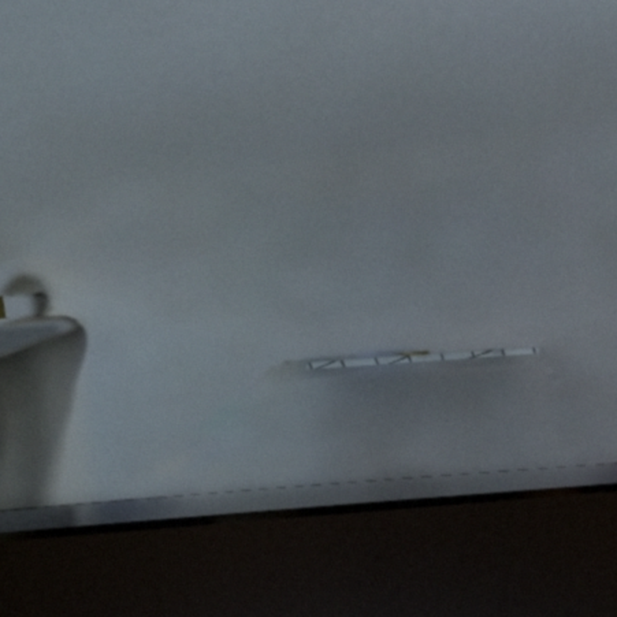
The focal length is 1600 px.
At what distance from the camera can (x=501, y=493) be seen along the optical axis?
4.431m

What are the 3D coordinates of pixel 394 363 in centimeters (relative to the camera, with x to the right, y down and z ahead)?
(21.8, 13.8, 404.9)

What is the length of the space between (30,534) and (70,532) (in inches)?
4.10

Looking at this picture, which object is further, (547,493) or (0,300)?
(547,493)

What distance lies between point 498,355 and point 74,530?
1.219 metres

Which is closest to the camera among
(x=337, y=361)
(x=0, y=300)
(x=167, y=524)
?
(x=0, y=300)

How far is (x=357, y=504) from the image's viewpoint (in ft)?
14.370

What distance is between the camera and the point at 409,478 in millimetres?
4343

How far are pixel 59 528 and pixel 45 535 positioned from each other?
42mm

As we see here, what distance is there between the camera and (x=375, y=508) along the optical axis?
14.341 ft

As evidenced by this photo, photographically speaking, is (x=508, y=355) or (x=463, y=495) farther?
(x=463, y=495)

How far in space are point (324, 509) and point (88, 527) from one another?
638 millimetres

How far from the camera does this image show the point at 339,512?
4355mm

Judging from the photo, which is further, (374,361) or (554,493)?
(554,493)

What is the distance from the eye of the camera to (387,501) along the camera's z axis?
439.2 centimetres

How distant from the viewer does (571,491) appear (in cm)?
444.4

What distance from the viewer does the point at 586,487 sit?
14.627 ft

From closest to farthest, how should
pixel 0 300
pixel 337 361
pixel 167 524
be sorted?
pixel 0 300 → pixel 337 361 → pixel 167 524

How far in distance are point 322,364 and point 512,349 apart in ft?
1.609

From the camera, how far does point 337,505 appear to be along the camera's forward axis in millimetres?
4373

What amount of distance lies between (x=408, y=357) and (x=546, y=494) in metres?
0.685

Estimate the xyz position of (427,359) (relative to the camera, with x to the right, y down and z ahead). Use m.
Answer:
(0.301, 0.128, 4.056)

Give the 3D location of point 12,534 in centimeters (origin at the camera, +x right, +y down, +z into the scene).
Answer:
(-78.3, 59.8, 425.3)
